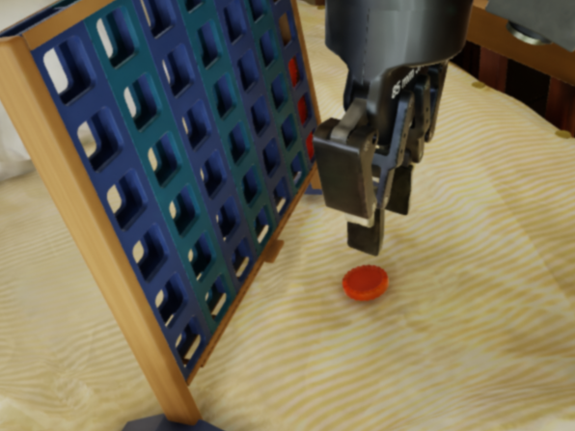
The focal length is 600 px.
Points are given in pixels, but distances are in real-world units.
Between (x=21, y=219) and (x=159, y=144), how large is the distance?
326 mm

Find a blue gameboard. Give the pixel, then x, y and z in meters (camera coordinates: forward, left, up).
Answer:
[219,32], at (0.344, 0.039, 0.105)

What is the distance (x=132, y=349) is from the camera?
307 millimetres

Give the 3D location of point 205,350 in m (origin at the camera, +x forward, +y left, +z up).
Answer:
(0.341, 0.047, -0.076)

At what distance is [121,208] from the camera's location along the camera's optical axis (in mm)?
294

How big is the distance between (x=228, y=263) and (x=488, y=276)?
176 mm

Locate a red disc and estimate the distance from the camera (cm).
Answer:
(359,286), 42.1 cm

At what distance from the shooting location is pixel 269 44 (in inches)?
16.53

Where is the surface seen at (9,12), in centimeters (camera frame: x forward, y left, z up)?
(65.7, 30.5, 22.3)

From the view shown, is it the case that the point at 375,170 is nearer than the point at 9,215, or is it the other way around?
the point at 375,170

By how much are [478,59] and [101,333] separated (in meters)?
1.318

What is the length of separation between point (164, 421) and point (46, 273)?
0.218m

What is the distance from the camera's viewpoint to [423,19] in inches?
11.21

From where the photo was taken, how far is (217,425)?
358 mm

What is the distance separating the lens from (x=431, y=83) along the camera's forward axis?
38.4 centimetres

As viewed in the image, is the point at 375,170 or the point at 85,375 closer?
the point at 375,170

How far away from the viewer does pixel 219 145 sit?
0.349 meters

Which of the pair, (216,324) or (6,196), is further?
(6,196)

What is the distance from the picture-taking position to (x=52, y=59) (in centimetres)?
66.3
